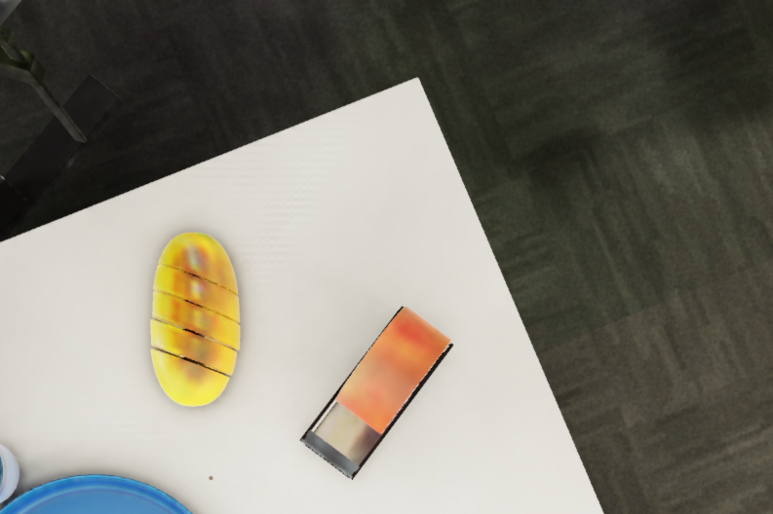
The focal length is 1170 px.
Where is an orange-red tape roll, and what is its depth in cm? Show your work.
Position in the image: (378, 379)
Endpoints: (325, 460), (428, 323)
Size in pixels = sqrt((428 - 325)^2 + (460 - 323)^2) = 171 px
True size: about 14.6 cm
Distance = focal length * true size / size in pixels = 1170 * 14.6 / 171 = 99.9 cm
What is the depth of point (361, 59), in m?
2.151
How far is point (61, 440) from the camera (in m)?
1.047
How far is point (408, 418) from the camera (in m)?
1.061
